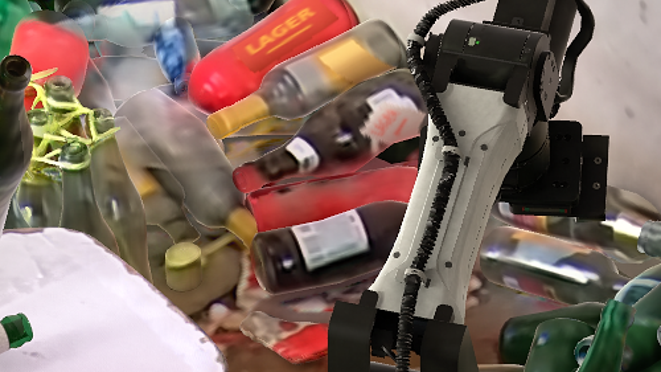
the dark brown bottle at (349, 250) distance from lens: 3.21 metres.
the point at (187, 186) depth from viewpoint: 3.30 metres.
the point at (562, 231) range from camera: 3.21 metres.
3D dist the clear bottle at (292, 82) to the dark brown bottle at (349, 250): 0.21 metres.
